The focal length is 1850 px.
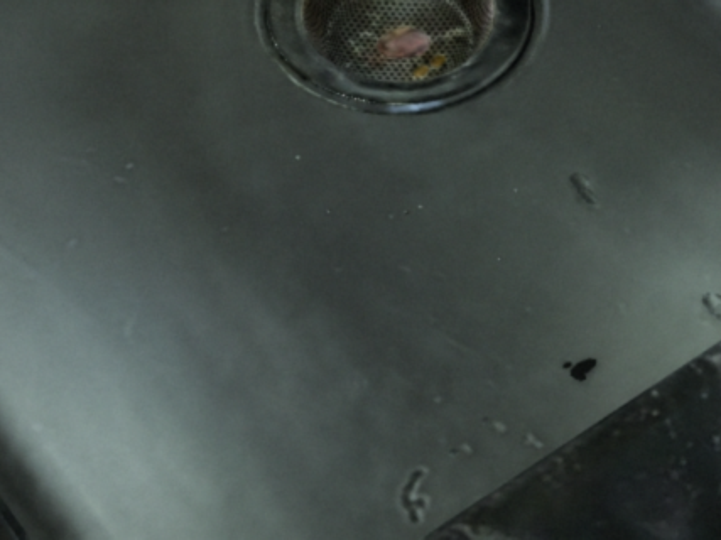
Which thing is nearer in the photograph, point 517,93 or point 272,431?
point 272,431

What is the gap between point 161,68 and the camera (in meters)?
0.733

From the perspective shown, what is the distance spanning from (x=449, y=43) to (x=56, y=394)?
0.782 ft

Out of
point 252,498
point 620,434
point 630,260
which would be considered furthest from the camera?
point 630,260

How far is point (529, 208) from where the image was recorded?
68.6 cm

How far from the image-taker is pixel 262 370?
2.102 ft

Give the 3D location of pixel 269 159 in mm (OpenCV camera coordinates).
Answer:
(-35, -42, 704)

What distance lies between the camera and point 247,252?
26.55 inches

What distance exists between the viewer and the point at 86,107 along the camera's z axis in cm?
71.9

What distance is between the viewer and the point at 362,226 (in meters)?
0.682

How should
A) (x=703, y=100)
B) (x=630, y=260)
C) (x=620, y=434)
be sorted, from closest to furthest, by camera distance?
(x=620, y=434)
(x=630, y=260)
(x=703, y=100)

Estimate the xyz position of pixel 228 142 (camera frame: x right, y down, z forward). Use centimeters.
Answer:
(-5.0, -4.9, 70.9)

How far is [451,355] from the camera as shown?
2.112 ft

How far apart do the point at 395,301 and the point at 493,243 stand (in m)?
0.045

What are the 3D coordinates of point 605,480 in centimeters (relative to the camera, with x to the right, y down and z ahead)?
(6.0, 5.1, 45.1)

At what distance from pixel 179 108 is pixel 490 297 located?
0.150m

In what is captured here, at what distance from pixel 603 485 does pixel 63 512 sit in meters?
0.222

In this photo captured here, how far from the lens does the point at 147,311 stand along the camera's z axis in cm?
65.7

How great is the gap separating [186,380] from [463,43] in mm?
212

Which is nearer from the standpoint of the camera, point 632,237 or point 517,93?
point 632,237

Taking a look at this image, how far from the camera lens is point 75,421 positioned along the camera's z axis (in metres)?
0.628

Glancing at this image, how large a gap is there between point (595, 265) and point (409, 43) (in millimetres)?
150

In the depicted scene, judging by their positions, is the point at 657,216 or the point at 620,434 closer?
the point at 620,434
